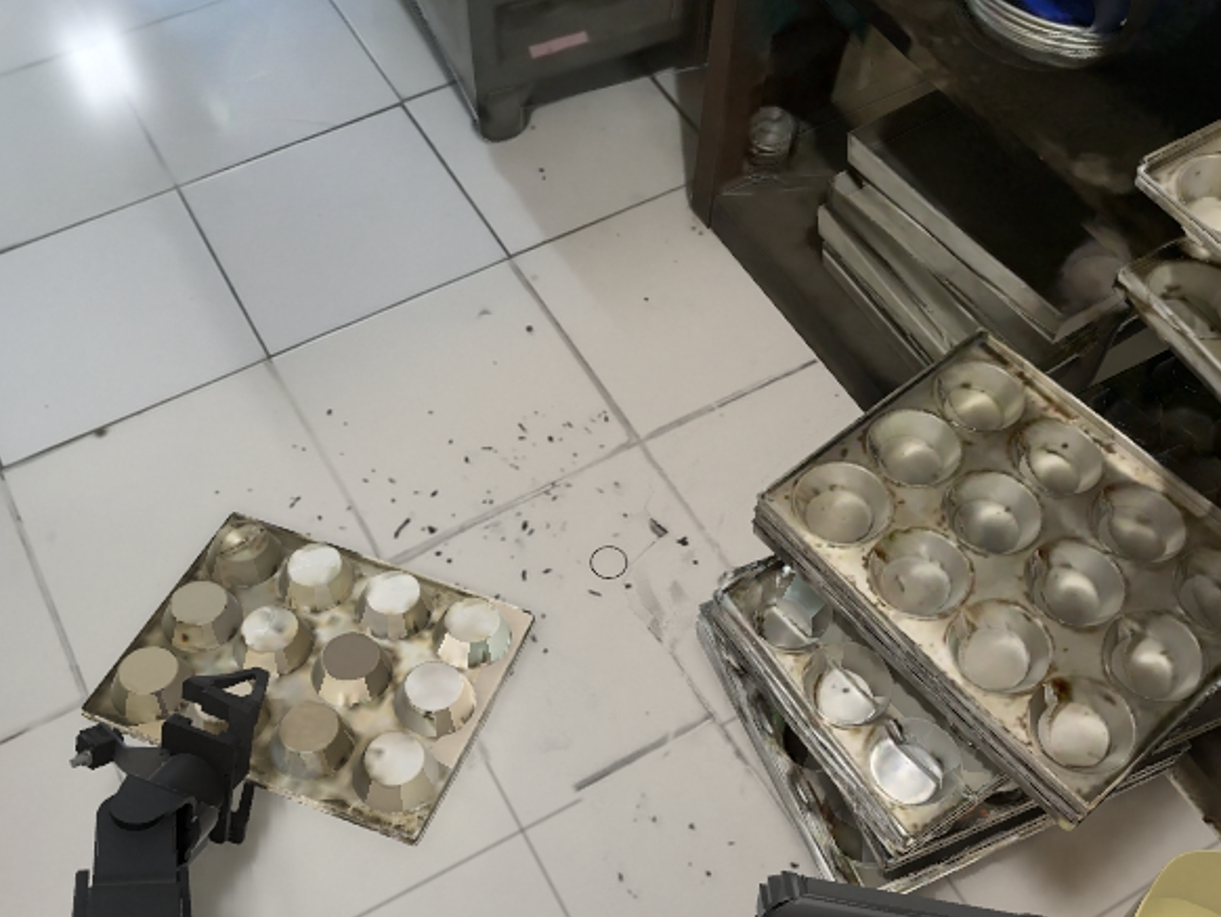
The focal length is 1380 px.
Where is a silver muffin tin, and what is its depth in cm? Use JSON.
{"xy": [1115, 571], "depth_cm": 107.4}
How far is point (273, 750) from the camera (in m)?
1.205
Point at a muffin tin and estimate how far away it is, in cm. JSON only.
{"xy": [1050, 808], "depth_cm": 100.6}
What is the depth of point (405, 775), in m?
1.176
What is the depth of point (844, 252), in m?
1.412
